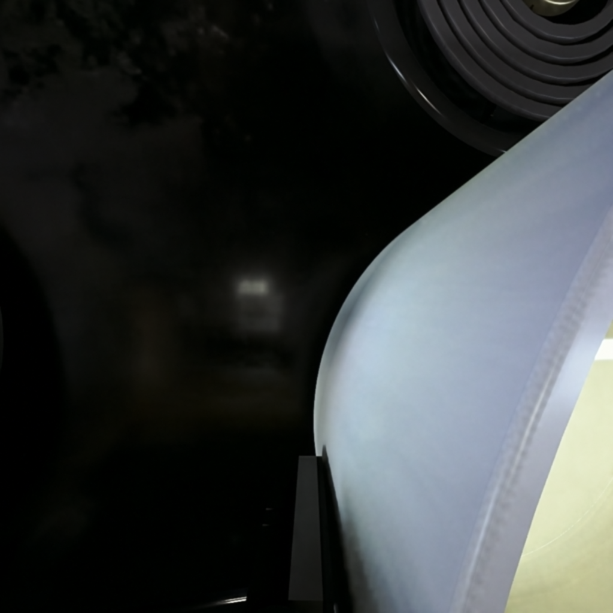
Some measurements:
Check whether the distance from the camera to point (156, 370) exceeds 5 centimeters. Yes
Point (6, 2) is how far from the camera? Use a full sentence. The depth at point (6, 2) is 12 centimeters.
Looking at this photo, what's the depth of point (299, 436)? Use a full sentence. From the lens, point (299, 436) is about 14 centimeters away.
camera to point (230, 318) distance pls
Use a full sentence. In camera coordinates, point (230, 318) has a depth of 13 centimeters.
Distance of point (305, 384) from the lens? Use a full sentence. The depth of point (305, 384) is 14 centimeters.
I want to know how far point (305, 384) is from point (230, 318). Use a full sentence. From point (305, 384) to point (230, 318) it is 6 centimeters.
